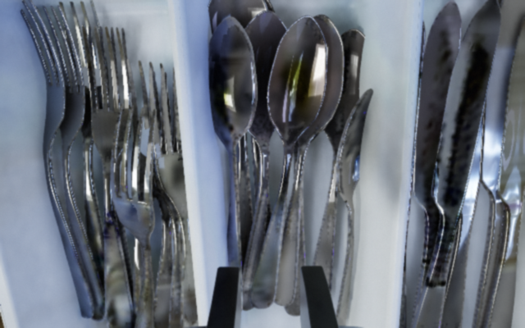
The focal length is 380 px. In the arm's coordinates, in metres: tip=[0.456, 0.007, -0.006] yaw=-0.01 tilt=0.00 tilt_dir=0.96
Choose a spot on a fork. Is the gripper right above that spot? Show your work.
Fork: pixel (166, 257)
Spot straight below the gripper: (267, 205)
Offset right in the image ≈ -0.057 m
Offset up in the image ≈ -0.033 m
Image right, in the arm's axes = (cos(yaw), sin(yaw)) = (cos(-0.01), sin(-0.01)) = (1.000, -0.010)
Image up, in the arm's axes = (-sin(yaw), cos(yaw)) = (0.010, 1.000)
Move = offset right · image right + offset up · image up = -0.057 · (1.000, -0.010) + (-0.033) · (0.010, 1.000) = (-0.057, -0.032) m
Target = tip + move = (0.456, 0.007) + (-0.057, -0.032) = (0.399, -0.025) m
Distance to move = √((-0.057)² + (-0.032)²) = 0.065 m
Lined up (within 0.02 m)? 0.065 ≥ 0.02, so no
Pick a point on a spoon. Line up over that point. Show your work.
Spoon: pixel (303, 84)
Spot straight below the gripper: (267, 205)
Offset right in the image ≈ 0.017 m
Offset up in the image ≈ 0.064 m
Image right, in the arm's axes = (cos(yaw), sin(yaw)) = (cos(-0.01), sin(-0.01)) = (1.000, -0.010)
Image up, in the arm's axes = (-sin(yaw), cos(yaw)) = (0.010, 1.000)
Move = offset right · image right + offset up · image up = 0.017 · (1.000, -0.010) + 0.064 · (0.010, 1.000) = (0.018, 0.064) m
Target = tip + move = (0.456, 0.007) + (0.018, 0.064) = (0.474, 0.071) m
Distance to move = √(0.018² + 0.064²) = 0.066 m
Lined up before the move (within 0.02 m)? 0.066 ≥ 0.02, so no
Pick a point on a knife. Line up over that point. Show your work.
Knife: pixel (456, 117)
Spot straight below the gripper: (267, 205)
Offset right in the image ≈ 0.100 m
Offset up in the image ≈ 0.046 m
Image right, in the arm's axes = (cos(yaw), sin(yaw)) = (cos(-0.01), sin(-0.01)) = (1.000, -0.010)
Image up, in the arm's axes = (-sin(yaw), cos(yaw)) = (0.010, 1.000)
Move = offset right · image right + offset up · image up = 0.100 · (1.000, -0.010) + 0.046 · (0.010, 1.000) = (0.100, 0.045) m
Target = tip + move = (0.456, 0.007) + (0.100, 0.045) = (0.556, 0.052) m
Distance to move = √(0.100² + 0.045²) = 0.110 m
Lined up before the move (within 0.02 m)? 0.110 ≥ 0.02, so no
